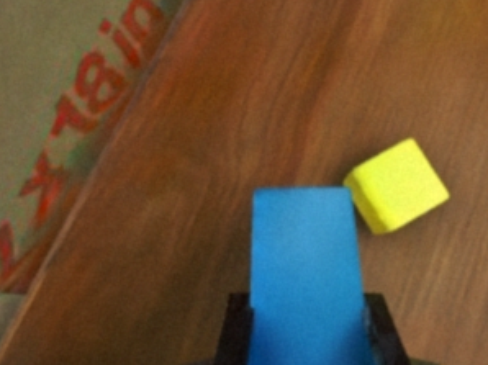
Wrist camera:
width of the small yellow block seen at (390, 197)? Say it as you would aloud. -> Thirty-six millimetres.
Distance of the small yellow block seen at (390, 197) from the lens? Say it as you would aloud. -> One hundred seventy-two millimetres.
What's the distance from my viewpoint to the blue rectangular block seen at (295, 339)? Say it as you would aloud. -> One hundred four millimetres.
